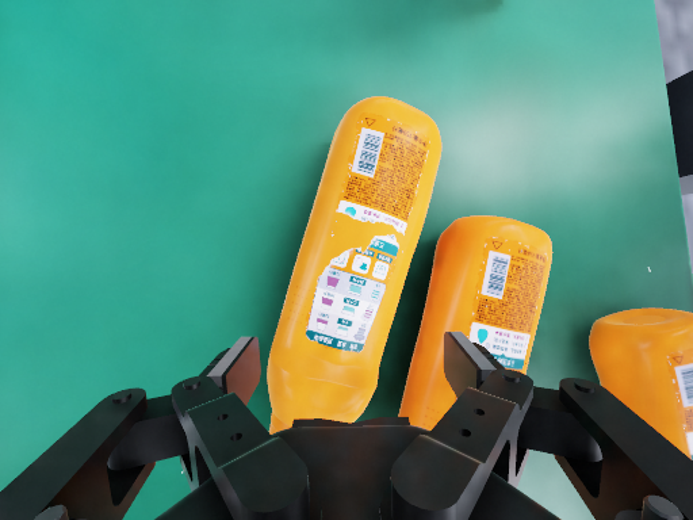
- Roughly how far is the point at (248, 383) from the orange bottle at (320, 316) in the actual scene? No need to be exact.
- 9 centimetres.
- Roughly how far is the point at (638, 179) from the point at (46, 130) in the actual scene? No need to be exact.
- 57 centimetres.
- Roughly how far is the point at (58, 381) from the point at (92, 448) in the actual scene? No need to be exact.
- 23 centimetres.
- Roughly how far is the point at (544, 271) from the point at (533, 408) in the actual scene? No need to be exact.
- 18 centimetres.
